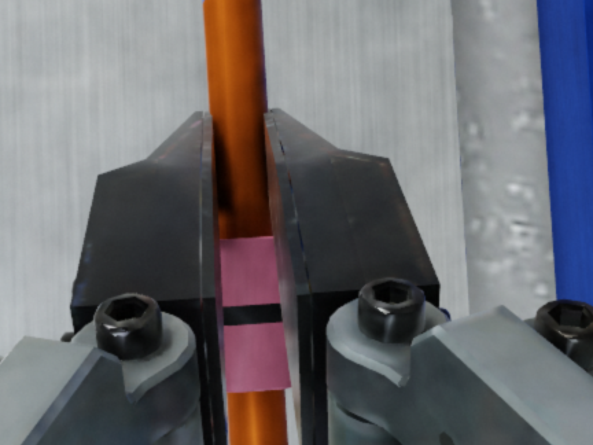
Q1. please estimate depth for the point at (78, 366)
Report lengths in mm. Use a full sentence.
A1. The distance from the camera to the point at (78, 366) is 60 millimetres.

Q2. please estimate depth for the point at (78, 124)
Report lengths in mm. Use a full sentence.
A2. The distance from the camera to the point at (78, 124) is 192 millimetres.

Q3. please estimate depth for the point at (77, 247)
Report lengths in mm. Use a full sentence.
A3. The distance from the camera to the point at (77, 247) is 191 millimetres.

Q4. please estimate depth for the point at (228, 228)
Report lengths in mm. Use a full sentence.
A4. The distance from the camera to the point at (228, 228) is 130 millimetres.

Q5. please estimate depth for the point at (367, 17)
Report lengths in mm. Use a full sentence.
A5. The distance from the camera to the point at (367, 17) is 206 millimetres.

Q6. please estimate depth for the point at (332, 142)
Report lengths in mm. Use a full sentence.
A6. The distance from the camera to the point at (332, 142) is 203 millimetres.

